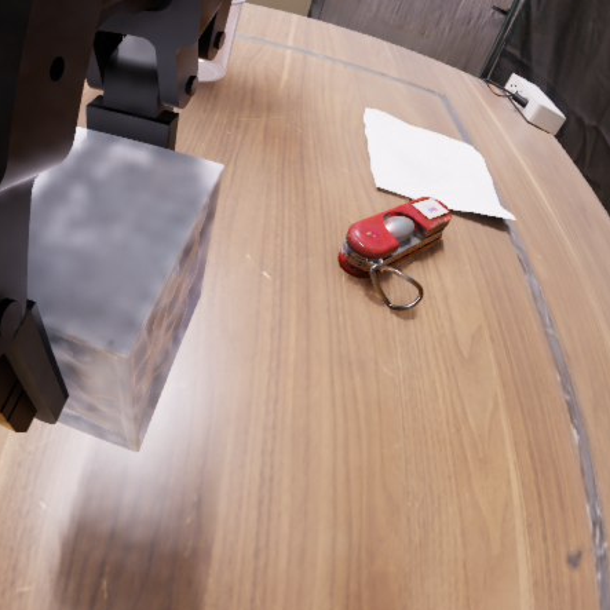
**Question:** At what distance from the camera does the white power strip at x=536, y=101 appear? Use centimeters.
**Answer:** About 65cm.

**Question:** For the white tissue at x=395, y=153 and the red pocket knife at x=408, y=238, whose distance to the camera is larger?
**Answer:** The white tissue.

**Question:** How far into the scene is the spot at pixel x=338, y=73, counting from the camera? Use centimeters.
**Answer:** About 53cm.

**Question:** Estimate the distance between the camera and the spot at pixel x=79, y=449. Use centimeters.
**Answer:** About 18cm.

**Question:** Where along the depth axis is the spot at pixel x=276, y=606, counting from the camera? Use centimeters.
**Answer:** About 16cm.

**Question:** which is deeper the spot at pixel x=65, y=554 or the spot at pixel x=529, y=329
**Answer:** The spot at pixel x=529, y=329.

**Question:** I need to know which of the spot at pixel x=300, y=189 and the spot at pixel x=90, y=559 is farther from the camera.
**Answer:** The spot at pixel x=300, y=189.

